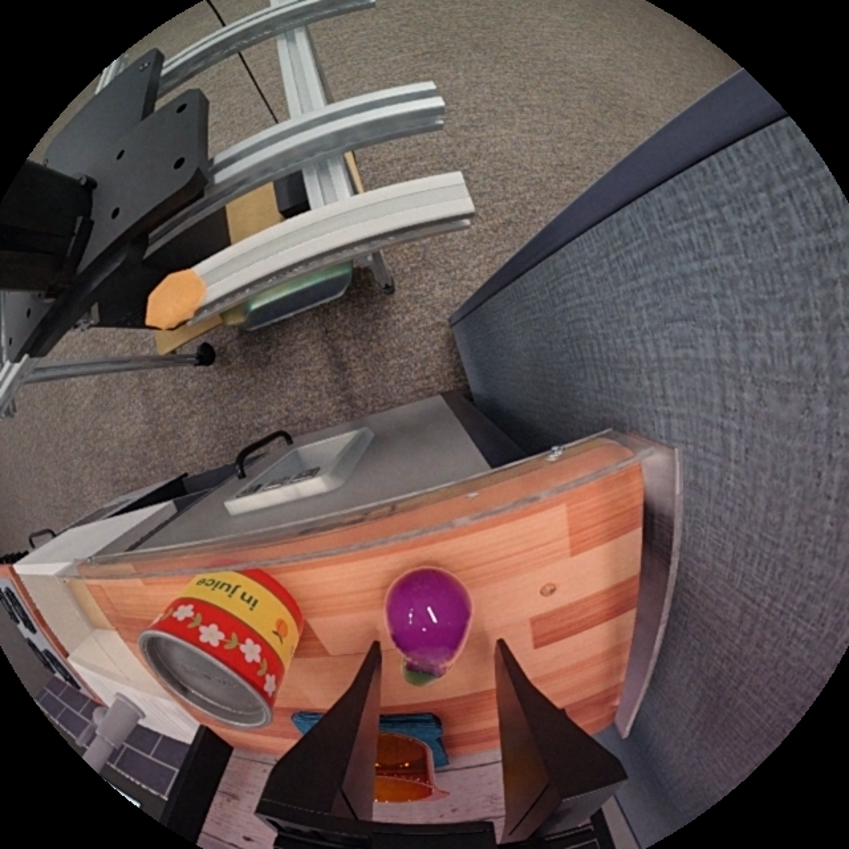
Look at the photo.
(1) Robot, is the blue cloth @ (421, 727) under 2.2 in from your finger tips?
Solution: No
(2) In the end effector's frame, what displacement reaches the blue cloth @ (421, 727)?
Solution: Left 0.3 in, then down 4.0 in, then forward 0.9 in
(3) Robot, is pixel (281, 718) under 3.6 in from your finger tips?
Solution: No
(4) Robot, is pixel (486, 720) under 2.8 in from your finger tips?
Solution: No
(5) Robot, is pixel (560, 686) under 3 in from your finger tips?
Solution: No
